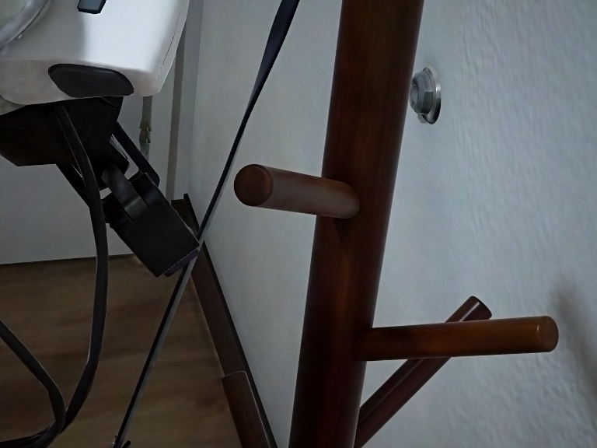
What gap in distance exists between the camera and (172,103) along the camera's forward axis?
7.859 feet

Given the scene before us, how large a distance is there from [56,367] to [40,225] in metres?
0.278

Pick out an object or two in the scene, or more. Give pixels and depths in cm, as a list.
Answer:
- coat rack [378,70]: 69.3 cm

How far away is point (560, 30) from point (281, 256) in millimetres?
889

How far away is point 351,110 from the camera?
0.710 metres

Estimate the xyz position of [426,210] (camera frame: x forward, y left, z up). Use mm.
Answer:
(1442, -130, 14)

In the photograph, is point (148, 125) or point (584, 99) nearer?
point (584, 99)

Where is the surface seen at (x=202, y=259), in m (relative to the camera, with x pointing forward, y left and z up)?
(2.420, 0.163, -0.060)

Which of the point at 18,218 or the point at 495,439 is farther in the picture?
the point at 18,218

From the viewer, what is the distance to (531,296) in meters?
1.226

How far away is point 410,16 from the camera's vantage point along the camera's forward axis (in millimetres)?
680

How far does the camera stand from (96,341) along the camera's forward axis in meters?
0.595

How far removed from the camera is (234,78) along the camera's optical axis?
2141mm

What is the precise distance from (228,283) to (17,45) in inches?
68.46

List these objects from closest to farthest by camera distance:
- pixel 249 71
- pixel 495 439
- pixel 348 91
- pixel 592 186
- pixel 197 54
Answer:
pixel 348 91
pixel 592 186
pixel 495 439
pixel 249 71
pixel 197 54

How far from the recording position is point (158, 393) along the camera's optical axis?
228.9cm

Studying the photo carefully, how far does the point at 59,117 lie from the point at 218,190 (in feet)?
0.658

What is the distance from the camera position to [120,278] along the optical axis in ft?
8.197
